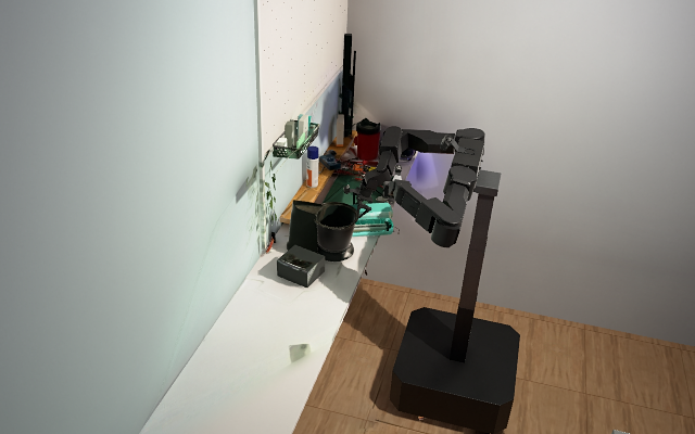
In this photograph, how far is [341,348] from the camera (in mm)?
3880

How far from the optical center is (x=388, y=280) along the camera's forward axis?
14.442 feet

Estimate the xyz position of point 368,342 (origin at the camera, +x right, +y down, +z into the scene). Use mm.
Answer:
(124, 732, 3935)

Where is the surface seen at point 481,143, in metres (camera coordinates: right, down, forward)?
(0.599, -0.327, 3.007)

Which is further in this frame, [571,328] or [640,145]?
[571,328]

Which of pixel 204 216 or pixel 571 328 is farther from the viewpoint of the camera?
pixel 571 328

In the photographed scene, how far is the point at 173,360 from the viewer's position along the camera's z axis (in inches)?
89.04

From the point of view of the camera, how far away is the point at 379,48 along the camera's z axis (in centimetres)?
361.8

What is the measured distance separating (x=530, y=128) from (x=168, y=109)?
2259 mm

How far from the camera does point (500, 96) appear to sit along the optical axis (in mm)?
3569

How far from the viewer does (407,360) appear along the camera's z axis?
3.464 metres

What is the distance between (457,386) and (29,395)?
223.1 centimetres

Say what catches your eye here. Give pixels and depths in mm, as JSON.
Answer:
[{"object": "black round container", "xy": [338, 214], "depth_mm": 2993}, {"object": "red thermos jug", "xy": [366, 138], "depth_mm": 3655}, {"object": "teal housing", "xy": [384, 211], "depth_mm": 3106}]

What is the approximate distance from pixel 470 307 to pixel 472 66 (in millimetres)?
1256

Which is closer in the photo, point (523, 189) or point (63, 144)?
point (63, 144)

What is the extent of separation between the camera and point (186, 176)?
210.7 centimetres

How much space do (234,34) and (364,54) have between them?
1.504 meters

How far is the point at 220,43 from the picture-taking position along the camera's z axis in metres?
2.176
